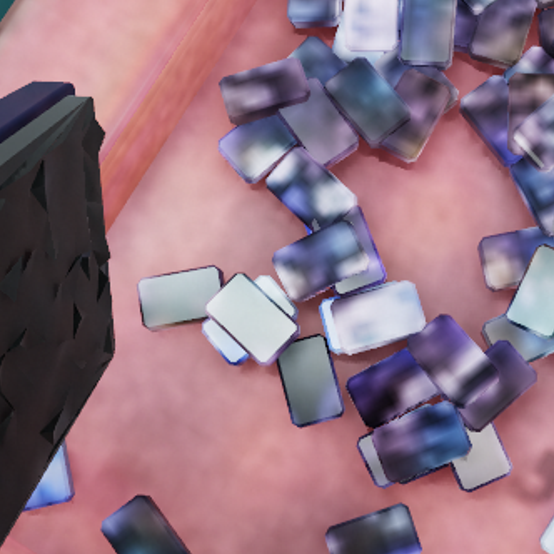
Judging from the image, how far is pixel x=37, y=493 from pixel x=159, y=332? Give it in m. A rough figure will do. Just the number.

0.03

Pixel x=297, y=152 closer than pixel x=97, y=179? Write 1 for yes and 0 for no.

0

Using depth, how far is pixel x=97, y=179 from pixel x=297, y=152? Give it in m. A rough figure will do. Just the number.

0.07

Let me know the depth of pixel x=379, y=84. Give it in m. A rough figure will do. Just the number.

0.16

